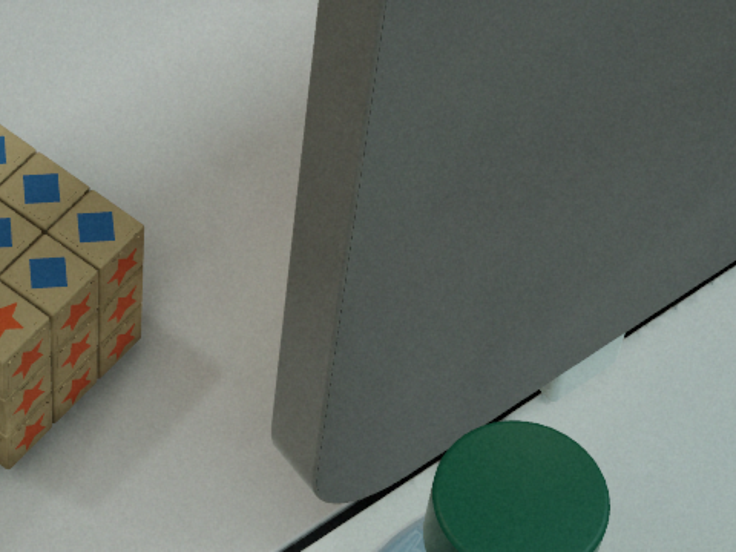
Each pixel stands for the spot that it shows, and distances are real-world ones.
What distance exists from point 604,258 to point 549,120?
0.300 ft

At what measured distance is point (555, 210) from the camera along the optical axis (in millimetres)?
595

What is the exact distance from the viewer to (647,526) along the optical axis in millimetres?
682

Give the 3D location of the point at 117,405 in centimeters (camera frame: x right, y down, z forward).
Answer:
(-6.9, 3.6, 68.7)

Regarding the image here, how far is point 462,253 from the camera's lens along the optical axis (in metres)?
0.577

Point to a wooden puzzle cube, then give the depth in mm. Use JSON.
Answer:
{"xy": [54, 269], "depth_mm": 642}

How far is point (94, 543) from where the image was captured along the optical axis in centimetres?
66.3

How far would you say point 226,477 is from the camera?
0.678 m

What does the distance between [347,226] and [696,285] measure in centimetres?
22.4

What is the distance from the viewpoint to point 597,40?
0.542 meters

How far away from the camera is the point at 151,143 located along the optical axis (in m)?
0.737

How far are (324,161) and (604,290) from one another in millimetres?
154

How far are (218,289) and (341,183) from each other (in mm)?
195

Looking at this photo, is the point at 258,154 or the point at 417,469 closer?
the point at 417,469

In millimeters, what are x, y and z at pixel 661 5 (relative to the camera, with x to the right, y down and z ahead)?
(64, -59, 550)

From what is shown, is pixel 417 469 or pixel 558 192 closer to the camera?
pixel 558 192

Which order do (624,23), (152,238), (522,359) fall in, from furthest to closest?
(152,238), (522,359), (624,23)

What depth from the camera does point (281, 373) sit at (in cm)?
60.1
